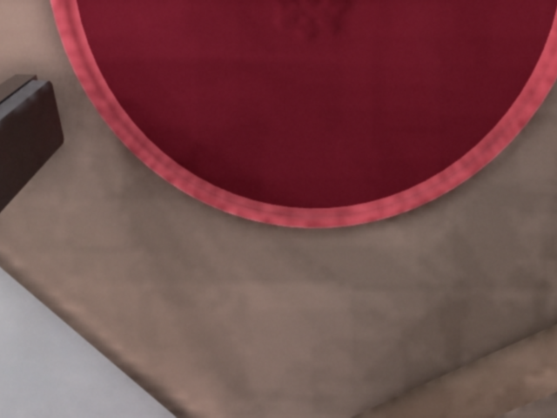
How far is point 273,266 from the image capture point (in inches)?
5.23

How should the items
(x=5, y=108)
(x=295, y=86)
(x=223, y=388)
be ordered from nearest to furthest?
(x=5, y=108) → (x=295, y=86) → (x=223, y=388)

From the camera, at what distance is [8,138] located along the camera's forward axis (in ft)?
0.281

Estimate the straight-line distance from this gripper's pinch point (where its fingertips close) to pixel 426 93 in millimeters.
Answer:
21

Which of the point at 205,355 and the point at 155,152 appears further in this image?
the point at 205,355

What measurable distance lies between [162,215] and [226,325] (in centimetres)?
3.3

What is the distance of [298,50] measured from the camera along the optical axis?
105mm

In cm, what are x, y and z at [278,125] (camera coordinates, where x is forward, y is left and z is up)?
(11.2, 0.0, 1.6)

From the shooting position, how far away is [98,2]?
10.3cm

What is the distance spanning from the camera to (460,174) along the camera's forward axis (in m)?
0.114

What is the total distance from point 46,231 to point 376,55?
81 millimetres

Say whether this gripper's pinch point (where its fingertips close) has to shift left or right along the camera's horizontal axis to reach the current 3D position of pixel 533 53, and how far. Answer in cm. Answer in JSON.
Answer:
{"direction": "right", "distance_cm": 3.7}

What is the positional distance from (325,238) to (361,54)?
42mm

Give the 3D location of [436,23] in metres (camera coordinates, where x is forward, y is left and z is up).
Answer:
(0.101, -0.027, 0.032)

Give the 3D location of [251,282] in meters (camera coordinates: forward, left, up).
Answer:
(0.136, 0.006, -0.017)

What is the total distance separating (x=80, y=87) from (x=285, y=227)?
0.050m

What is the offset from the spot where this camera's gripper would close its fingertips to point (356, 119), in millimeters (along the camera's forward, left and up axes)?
(11, -7, 1)

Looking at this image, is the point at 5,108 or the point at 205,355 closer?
the point at 5,108

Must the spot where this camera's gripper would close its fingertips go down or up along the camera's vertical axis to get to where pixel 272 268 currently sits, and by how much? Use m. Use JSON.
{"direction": "down", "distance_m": 0.030}

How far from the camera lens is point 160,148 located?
4.58 inches

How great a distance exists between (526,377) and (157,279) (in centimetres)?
8.7

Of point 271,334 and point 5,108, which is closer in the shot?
point 5,108

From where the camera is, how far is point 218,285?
5.37 inches

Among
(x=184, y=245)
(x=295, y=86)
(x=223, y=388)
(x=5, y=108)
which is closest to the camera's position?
(x=5, y=108)

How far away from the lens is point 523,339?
140 millimetres

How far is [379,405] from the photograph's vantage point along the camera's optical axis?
154 mm

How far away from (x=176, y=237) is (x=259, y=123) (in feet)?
0.114
